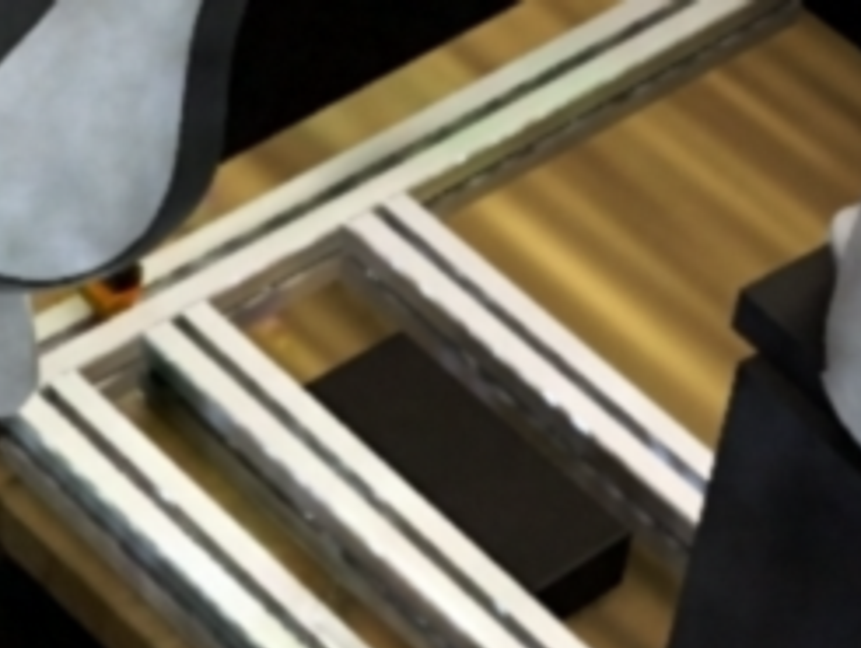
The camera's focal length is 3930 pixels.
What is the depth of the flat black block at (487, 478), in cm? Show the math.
Real size: about 15.5 cm
Edge pixels: (354, 357), (612, 591)
Size in the image = sqrt((612 - 354)^2 + (591 - 357)^2) = 348 px
Distance from the camera = focal length * real size / size in the image = 3930 * 15.5 / 348 = 175.0 cm
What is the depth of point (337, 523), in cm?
166.9
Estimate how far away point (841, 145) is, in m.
1.891
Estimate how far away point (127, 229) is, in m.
1.021
